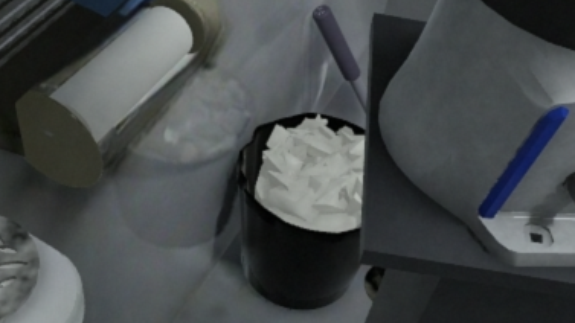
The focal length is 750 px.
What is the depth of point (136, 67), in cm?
64.0
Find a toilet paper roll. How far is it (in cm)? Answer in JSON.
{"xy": [168, 43], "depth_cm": 67.3}
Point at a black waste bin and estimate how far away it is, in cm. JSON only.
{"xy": [308, 275], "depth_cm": 122.8}
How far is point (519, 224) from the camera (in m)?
0.384
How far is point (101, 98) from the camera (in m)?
0.606
